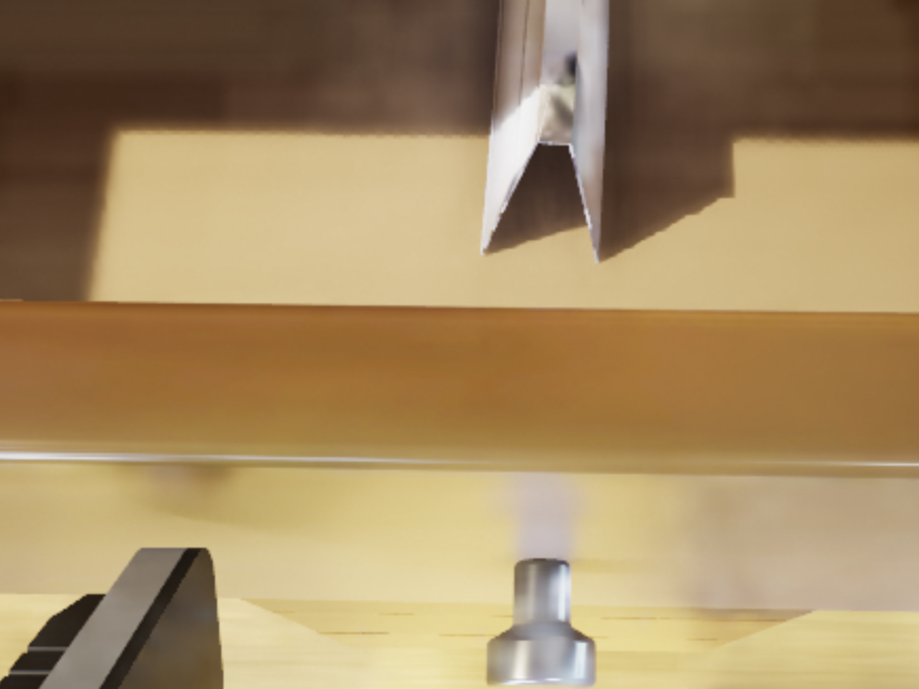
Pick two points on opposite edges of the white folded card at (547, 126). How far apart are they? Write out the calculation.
Physical span ≈ 2.3 cm
Edges: (491, 123), (604, 131)
Apparent span = sqrt((604 - 491)^2 + (131 - 123)^2) = 113 px
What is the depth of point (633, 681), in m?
1.14
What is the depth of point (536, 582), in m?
0.14
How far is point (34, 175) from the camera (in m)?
0.23
